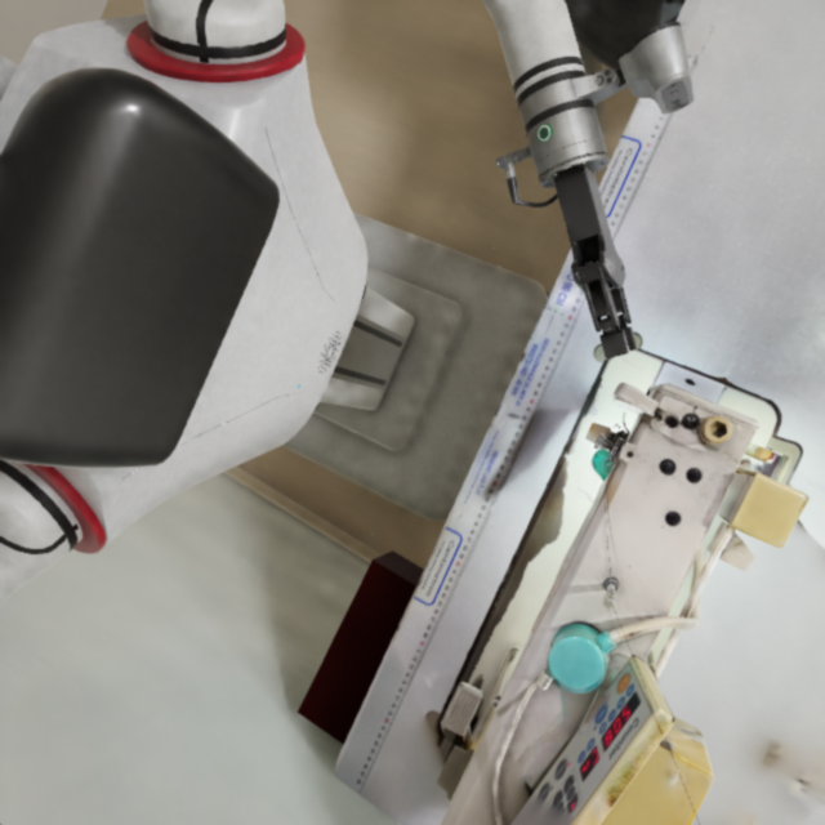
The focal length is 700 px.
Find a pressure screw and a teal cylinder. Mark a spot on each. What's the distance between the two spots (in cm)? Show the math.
Pressure screw: pixel (709, 427), depth ≈ 48.5 cm
Teal cylinder: pixel (576, 669), depth ≈ 49.5 cm
Difference in the image plane ≈ 19.4 cm
Depth difference = 49.5 − 48.5 = 1.0 cm
Straight-line distance = √(difference in the image plane² + depth difference²) = √(19.4² + 1.0²) = 19.4 cm
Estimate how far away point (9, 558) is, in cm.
43.5
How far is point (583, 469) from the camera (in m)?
0.745
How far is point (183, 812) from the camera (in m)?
0.654
